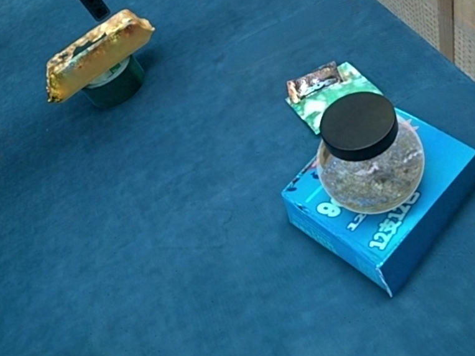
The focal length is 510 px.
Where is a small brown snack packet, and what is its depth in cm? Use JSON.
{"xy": [327, 72], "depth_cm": 69.6}
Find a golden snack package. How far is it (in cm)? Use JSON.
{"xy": [125, 25], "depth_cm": 78.1}
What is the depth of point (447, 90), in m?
0.619
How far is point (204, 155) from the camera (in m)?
0.691
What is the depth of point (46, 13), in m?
1.101
